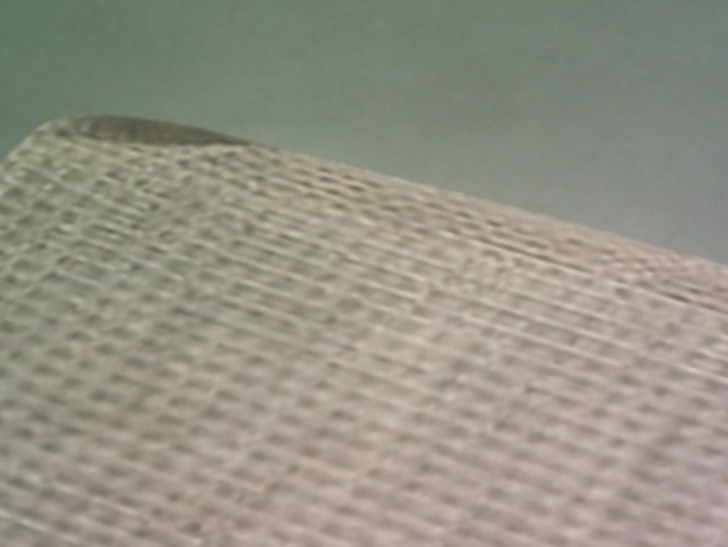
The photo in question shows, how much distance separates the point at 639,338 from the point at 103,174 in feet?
0.631

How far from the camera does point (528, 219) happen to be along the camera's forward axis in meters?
0.994

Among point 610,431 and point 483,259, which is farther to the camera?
point 483,259

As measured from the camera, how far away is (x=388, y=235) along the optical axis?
3.270 feet

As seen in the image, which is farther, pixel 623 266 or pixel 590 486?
pixel 623 266

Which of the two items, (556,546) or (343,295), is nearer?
(556,546)

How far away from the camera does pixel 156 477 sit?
929 millimetres

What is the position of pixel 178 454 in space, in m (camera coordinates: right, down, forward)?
(-0.053, 0.052, 0.936)

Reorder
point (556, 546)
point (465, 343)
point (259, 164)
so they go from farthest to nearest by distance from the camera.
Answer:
point (259, 164) > point (465, 343) > point (556, 546)

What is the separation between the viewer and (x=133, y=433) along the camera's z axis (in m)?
0.945

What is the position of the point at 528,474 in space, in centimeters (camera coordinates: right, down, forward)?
(4.6, 5.6, 91.1)

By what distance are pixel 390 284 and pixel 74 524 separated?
0.127 m

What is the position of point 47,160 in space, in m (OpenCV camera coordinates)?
(-0.101, -0.036, 1.047)

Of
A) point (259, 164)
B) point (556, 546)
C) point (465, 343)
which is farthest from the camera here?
point (259, 164)

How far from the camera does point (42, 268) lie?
100.7 centimetres

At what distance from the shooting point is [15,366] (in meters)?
0.974

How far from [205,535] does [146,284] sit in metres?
0.112

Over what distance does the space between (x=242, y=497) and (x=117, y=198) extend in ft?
0.479

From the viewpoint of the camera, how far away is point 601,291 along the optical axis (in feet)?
3.165

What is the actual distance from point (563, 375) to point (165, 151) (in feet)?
0.566

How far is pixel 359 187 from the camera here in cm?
101.6

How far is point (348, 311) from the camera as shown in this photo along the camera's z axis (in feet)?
3.192

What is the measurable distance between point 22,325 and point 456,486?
156mm
